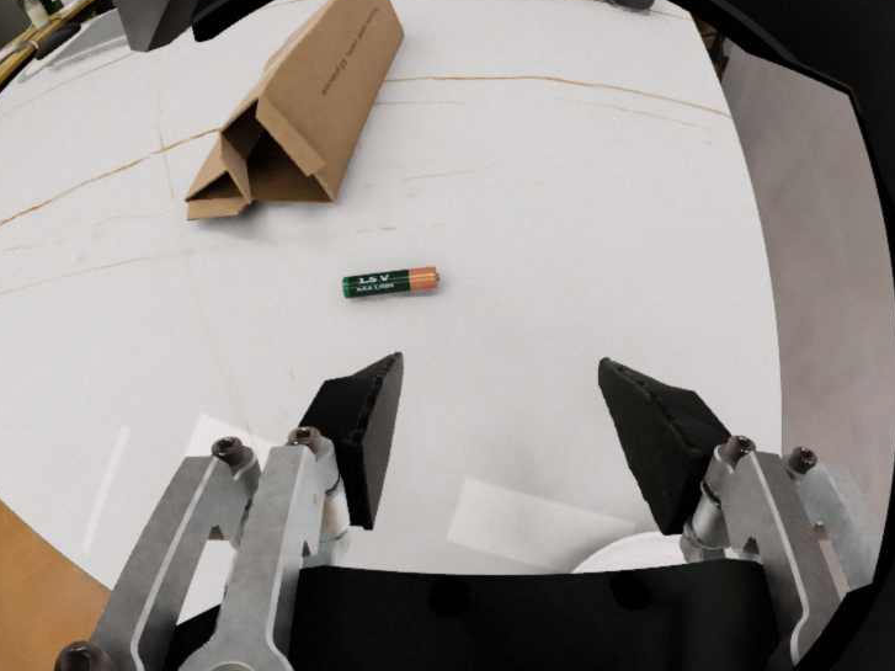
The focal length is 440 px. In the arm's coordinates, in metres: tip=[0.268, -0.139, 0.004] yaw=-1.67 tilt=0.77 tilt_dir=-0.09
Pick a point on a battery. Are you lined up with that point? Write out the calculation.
Battery: pixel (422, 280)
Where the gripper would land if it went straight down: (491, 413)
Gap right in the image: about -0.031 m
Gap up in the image: about 0.057 m
Image right, in the arm's axes = (cos(yaw), sin(yaw)) = (cos(-1.67), sin(-1.67)) = (-0.099, -0.995)
Image up, in the arm's axes = (-sin(yaw), cos(yaw)) = (0.995, -0.099)
Move = gap right * image right + gap up * image up = -0.031 * (-0.099, -0.995) + 0.057 * (0.995, -0.099) = (0.060, 0.025) m
New position = tip + move = (0.268, -0.139) + (0.060, 0.025) = (0.328, -0.114) m
Length of the move = sqrt(0.060^2 + 0.025^2) = 0.065 m
Lined up (within 0.02 m)? 0.065 >= 0.02, so no
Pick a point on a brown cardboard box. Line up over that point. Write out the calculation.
Brown cardboard box: pixel (344, 73)
Where the gripper would land if it went straight down: (491, 413)
Gap right in the image: about -0.086 m
Gap up in the image: about 0.190 m
Image right, in the arm's axes = (cos(yaw), sin(yaw)) = (cos(-1.67), sin(-1.67)) = (-0.099, -0.995)
Image up, in the arm's axes = (-sin(yaw), cos(yaw)) = (0.995, -0.099)
Move = gap right * image right + gap up * image up = -0.086 * (-0.099, -0.995) + 0.190 * (0.995, -0.099) = (0.198, 0.067) m
New position = tip + move = (0.268, -0.139) + (0.198, 0.067) = (0.466, -0.072) m
Length of the move = sqrt(0.198^2 + 0.067^2) = 0.209 m
Lined up before the move (within 0.02 m)? 0.209 >= 0.02, so no
